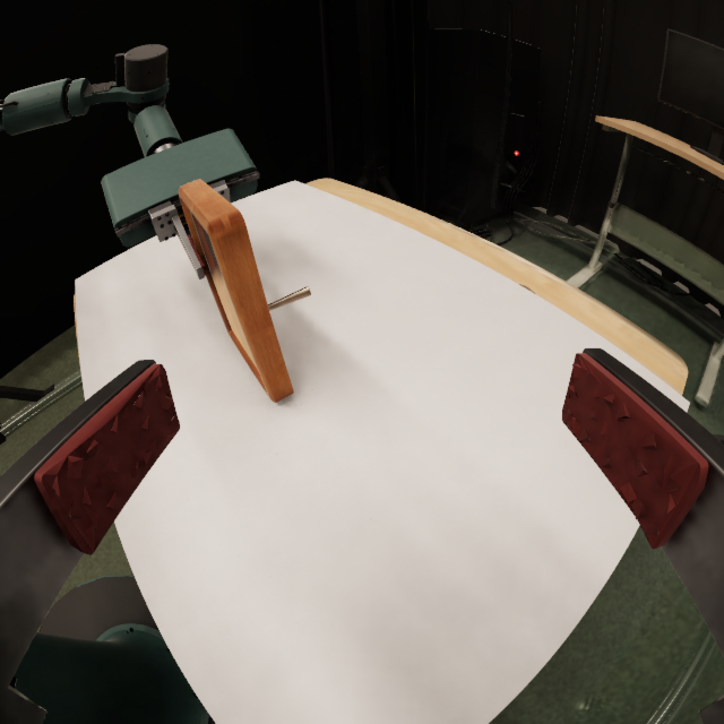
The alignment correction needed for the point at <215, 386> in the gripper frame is 15 centimetres left and 12 centimetres down.
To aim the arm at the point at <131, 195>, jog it 23 centimetres left and 7 centimetres up.
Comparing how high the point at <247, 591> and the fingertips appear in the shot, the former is lower.
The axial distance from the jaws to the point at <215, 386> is 23 centimetres.
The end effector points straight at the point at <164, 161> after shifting 21 centimetres left and 11 centimetres up.
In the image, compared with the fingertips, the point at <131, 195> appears higher.
